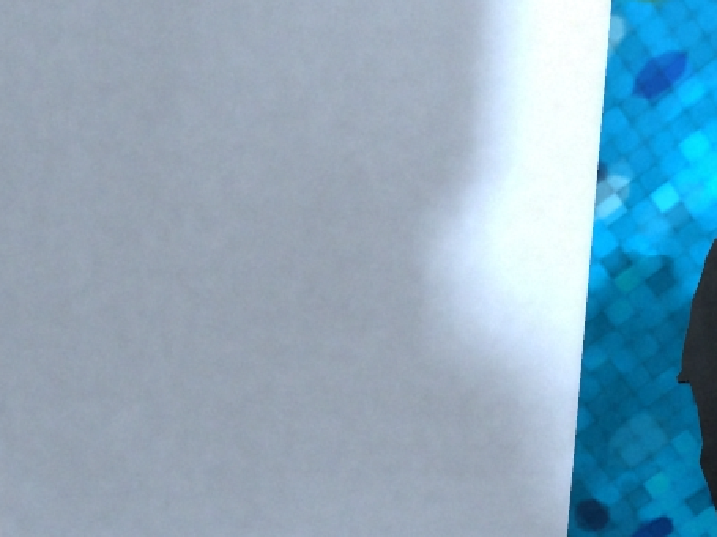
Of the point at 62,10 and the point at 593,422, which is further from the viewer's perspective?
the point at 593,422

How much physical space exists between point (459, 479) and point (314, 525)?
0.050ft

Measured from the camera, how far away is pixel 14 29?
76 millimetres

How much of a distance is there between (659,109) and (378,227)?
0.036m

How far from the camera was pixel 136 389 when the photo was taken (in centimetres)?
8.6

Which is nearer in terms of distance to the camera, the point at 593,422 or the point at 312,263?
the point at 312,263

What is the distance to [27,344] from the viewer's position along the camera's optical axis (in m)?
0.084

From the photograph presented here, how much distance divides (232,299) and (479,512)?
0.108ft

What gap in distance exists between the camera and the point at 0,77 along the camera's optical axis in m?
0.077

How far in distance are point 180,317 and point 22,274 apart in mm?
15

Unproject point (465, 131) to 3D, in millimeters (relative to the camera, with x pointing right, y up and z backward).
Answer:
(9, 12, -81)

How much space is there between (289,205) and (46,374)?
28 mm

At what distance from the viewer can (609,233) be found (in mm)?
102

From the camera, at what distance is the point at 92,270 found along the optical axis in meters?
0.082

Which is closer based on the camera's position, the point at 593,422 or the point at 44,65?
the point at 44,65

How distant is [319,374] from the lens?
0.087 m

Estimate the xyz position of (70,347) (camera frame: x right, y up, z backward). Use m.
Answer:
(-0.027, -0.007, -0.084)

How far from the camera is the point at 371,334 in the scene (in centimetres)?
8.6

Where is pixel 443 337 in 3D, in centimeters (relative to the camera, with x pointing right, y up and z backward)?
(0.8, -0.7, -8.7)

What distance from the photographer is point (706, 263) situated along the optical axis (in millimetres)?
86

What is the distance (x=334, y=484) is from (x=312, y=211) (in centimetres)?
2.8
